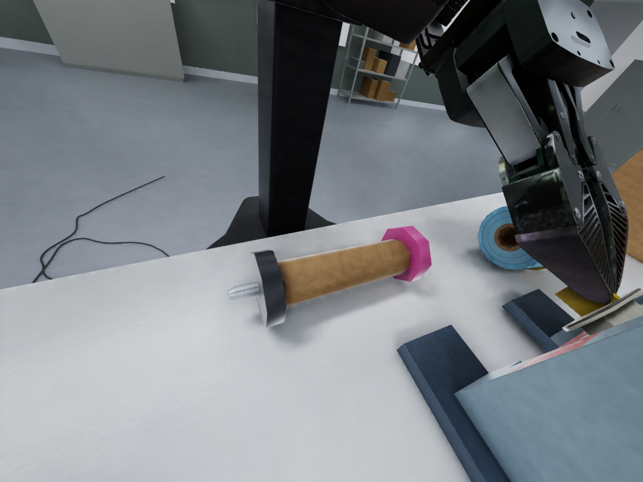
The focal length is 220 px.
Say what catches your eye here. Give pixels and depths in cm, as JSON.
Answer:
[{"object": "end disc", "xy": [420, 259], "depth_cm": 17.8}, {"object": "core", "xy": [300, 279], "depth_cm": 14.4}, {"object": "black end cap", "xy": [264, 279], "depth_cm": 12.5}]

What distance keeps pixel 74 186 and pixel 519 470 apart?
6.449ft

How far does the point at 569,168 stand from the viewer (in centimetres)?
11.5

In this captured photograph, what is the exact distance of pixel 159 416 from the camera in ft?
0.368

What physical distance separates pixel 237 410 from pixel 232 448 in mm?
15

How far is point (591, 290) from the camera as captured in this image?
121 mm

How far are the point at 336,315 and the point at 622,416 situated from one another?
0.435 feet

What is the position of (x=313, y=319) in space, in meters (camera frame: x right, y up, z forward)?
(-0.006, -0.059, 0.165)

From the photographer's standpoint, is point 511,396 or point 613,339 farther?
point 511,396

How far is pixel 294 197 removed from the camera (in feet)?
2.459

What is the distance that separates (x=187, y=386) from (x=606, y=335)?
189mm

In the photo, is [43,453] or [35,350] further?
[35,350]

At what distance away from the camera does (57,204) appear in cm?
115.4

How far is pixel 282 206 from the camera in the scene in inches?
29.72

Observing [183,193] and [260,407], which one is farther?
[183,193]

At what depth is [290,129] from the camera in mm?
584

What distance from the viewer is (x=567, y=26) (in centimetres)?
11.5

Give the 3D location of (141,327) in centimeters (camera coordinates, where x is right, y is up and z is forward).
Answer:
(-11.4, -5.5, 13.9)
